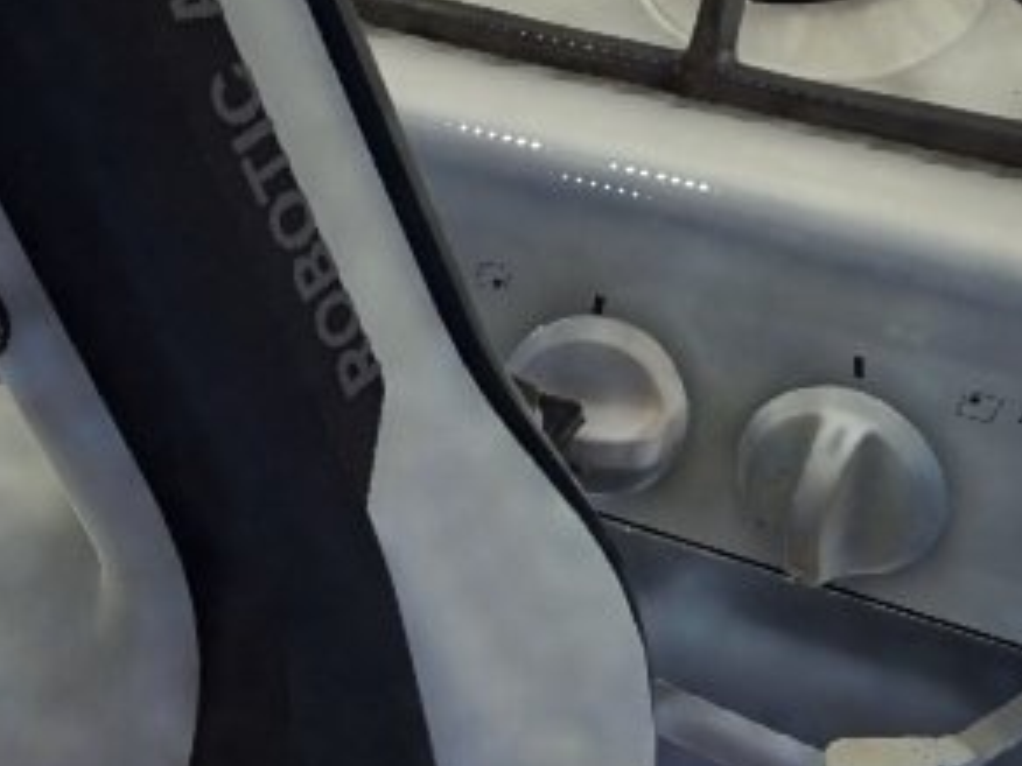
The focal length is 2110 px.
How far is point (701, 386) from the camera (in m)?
0.596
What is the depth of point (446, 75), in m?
0.628
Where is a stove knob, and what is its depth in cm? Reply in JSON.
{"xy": [880, 512], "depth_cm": 56.6}
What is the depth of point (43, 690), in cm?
26.6
